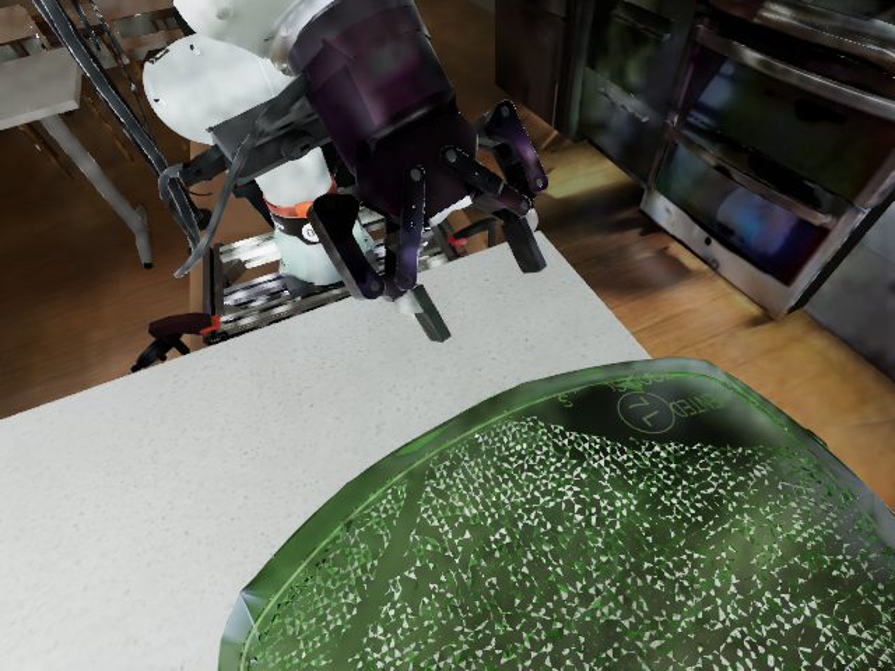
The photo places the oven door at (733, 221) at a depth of 1.51 meters.
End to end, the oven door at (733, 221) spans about 0.72 meters.
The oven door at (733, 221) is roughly 0.44 meters across.
